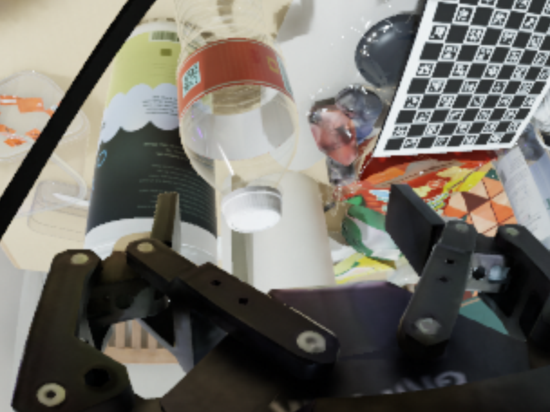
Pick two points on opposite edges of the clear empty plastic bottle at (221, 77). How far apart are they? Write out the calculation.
Physical size ≈ 6.2 cm
Edges: (177, 85), (287, 66)
Size in the image = √((287 − 177)² + (85 − 66)²) = 112 px
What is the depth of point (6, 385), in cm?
118.8
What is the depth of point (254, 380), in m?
0.072
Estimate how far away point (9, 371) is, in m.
1.222
